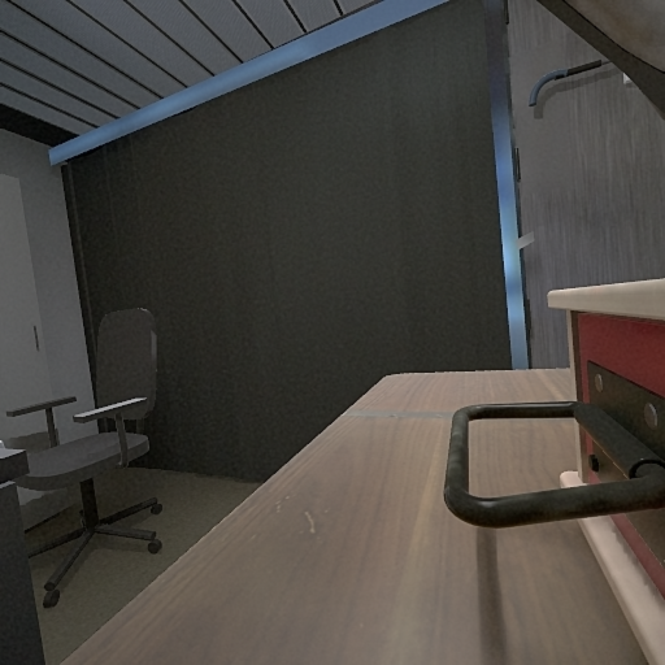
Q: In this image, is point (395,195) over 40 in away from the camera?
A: Yes
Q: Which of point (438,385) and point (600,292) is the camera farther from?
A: Point (438,385) sits farther back.
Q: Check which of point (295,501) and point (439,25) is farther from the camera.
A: Point (439,25) is deeper.
